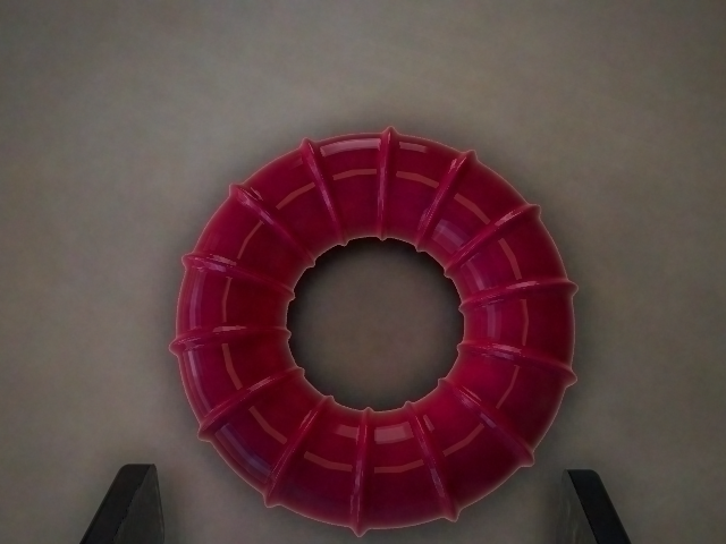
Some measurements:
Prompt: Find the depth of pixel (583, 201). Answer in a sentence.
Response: Seen from the camera, pixel (583, 201) lies at a depth of 0.182 m.

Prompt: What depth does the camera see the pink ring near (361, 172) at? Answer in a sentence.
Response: The scene depth at the pink ring near (361, 172) is 0.157 m.

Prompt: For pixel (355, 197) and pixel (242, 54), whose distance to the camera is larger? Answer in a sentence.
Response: Between pixel (355, 197) and pixel (242, 54), the object deeper in the scene is pixel (242, 54).

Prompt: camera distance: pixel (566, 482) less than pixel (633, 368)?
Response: yep

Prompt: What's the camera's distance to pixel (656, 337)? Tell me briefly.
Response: The camera sees pixel (656, 337) at a depth of 0.174 m.

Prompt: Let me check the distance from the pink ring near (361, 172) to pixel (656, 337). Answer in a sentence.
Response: The straight-line distance between the pink ring near (361, 172) and pixel (656, 337) is 0.087 m.

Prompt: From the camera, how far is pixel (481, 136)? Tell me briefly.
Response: The depth of pixel (481, 136) is 0.187 m.

